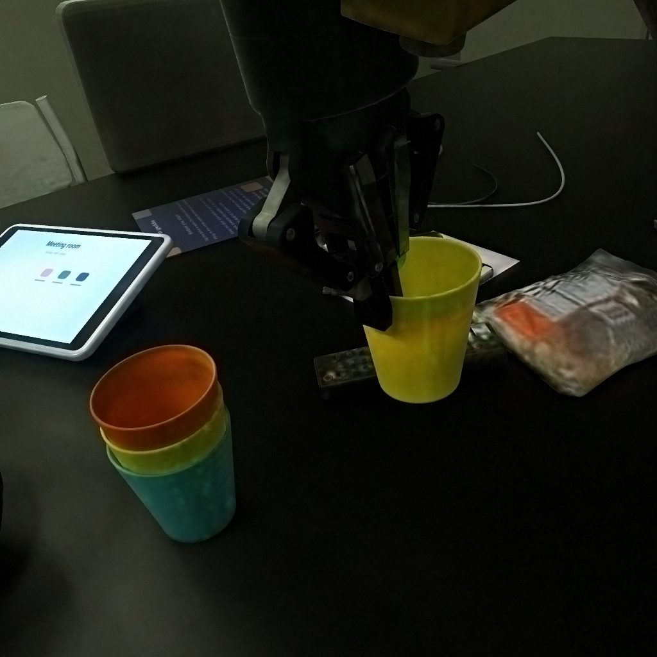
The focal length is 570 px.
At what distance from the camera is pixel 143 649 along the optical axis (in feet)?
1.117

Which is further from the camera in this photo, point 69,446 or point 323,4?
point 69,446

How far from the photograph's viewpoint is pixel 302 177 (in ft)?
0.772

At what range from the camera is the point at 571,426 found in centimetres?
44.8

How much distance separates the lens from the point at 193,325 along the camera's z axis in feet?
2.085

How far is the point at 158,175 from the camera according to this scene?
110.2cm

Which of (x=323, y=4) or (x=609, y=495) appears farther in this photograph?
(x=609, y=495)

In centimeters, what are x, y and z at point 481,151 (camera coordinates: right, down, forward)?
(26.9, -31.0, 100.3)

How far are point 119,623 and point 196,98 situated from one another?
98.9cm

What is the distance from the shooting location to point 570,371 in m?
0.480

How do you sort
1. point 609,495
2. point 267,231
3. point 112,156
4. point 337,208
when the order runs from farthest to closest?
point 112,156
point 609,495
point 337,208
point 267,231

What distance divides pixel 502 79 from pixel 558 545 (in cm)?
134.5

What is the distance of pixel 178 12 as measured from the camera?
1.028m

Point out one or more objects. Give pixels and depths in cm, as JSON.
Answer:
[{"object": "teal cup", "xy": [187, 491], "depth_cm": 35.8}, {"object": "orange cup", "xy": [144, 385], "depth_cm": 39.0}, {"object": "tablet", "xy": [67, 317], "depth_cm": 59.7}]

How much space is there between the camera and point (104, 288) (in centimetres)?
61.7

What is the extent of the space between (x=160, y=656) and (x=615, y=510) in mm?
303

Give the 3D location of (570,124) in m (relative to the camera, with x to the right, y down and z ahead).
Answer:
(0.454, -0.382, 1.071)

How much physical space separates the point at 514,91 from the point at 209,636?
132.1 cm
